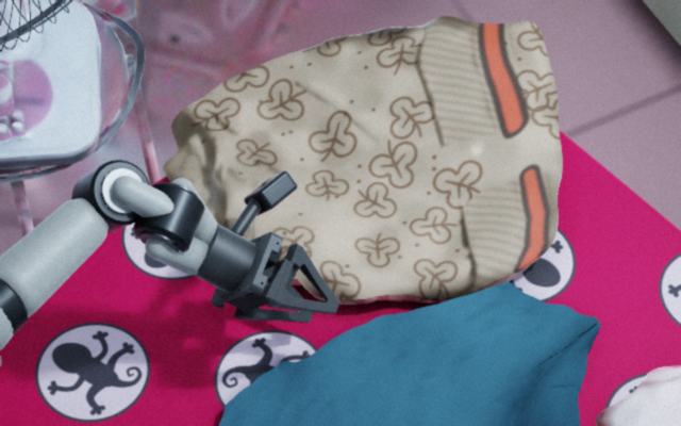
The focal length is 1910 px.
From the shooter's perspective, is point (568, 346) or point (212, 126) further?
point (212, 126)

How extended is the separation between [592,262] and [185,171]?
1.509 ft

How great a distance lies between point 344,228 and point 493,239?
160 mm

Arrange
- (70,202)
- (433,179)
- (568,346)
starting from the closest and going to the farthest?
(70,202), (568,346), (433,179)

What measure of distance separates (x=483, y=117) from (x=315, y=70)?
0.20 meters

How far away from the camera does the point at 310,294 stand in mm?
2046

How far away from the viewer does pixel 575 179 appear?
2.14 metres

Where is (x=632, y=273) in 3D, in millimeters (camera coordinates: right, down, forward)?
(315, 65, 2062)

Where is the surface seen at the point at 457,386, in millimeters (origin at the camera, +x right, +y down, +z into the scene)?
(119, 176, 1946)

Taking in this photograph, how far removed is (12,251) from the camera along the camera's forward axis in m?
1.80

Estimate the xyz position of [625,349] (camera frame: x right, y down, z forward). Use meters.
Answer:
(0.298, 0.143, 2.004)

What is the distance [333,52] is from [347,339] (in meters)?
0.38

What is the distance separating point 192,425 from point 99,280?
208 mm

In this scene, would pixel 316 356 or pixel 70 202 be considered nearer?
pixel 70 202

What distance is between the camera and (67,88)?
227.9 cm

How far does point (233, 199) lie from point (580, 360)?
41.4cm

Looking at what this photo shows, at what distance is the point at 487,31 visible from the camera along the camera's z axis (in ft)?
7.10

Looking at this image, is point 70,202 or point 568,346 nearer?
point 70,202

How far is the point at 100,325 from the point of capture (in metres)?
2.03

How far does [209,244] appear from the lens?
1900mm

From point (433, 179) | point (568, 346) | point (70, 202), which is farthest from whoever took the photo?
point (433, 179)

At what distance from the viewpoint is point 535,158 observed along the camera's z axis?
2.08 m

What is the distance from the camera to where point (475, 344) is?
6.451 ft
